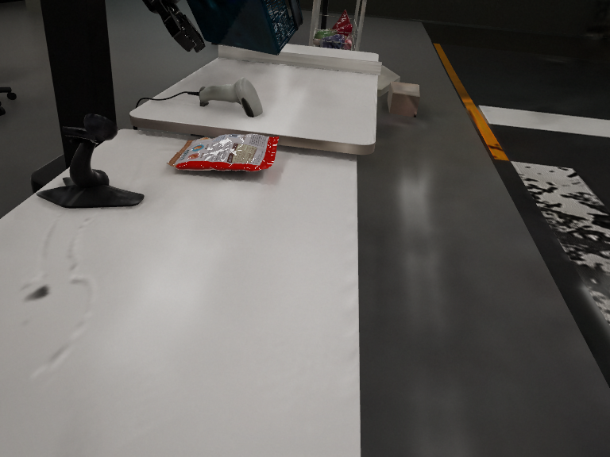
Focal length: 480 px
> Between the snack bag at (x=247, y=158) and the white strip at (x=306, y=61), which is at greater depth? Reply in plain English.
The white strip, by depth.
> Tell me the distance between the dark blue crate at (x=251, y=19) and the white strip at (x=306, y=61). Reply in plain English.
That's roughly 388 millimetres.
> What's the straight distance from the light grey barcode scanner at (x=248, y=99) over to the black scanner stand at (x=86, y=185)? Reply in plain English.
Around 489 millimetres, point to point.
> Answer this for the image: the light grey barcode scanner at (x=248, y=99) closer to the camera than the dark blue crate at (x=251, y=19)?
Yes
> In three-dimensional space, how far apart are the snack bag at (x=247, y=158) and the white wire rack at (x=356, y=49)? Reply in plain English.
Best guess: 1845 millimetres.
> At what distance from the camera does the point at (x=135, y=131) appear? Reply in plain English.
About 1176 millimetres.
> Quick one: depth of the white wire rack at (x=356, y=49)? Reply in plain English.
The camera is 2586 millimetres from the white wire rack at (x=356, y=49).
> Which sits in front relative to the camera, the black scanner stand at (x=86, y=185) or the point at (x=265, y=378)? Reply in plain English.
The point at (x=265, y=378) is in front.
